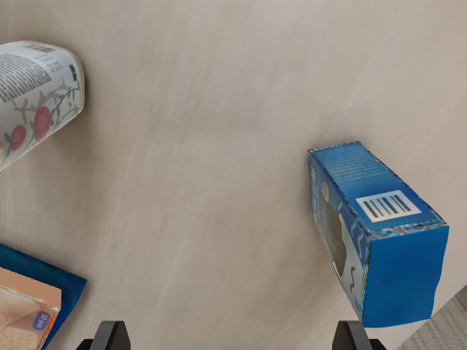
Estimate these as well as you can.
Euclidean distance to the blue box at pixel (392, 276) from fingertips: 0.13 metres.
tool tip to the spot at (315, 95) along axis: 0.20 metres.
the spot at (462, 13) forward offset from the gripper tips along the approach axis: 0.21 metres.
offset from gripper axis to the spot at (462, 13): Right: 0.18 metres, then up: 0.09 metres.
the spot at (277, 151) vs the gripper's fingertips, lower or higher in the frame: Higher.
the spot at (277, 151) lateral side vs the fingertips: Right.
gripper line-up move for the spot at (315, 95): Right: 0.07 metres, then up: 0.03 metres.
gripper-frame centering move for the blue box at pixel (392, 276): Right: 0.10 metres, then down: 0.05 metres.
